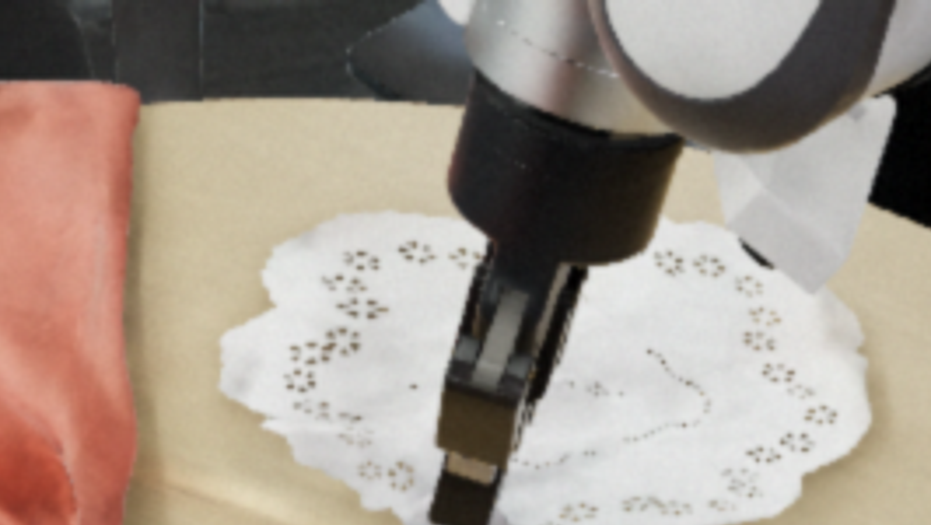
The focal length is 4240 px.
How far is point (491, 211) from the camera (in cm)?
142.0
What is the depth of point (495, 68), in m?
1.39
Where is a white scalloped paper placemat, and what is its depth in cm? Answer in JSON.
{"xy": [607, 323], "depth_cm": 162.2}
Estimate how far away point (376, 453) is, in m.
1.54
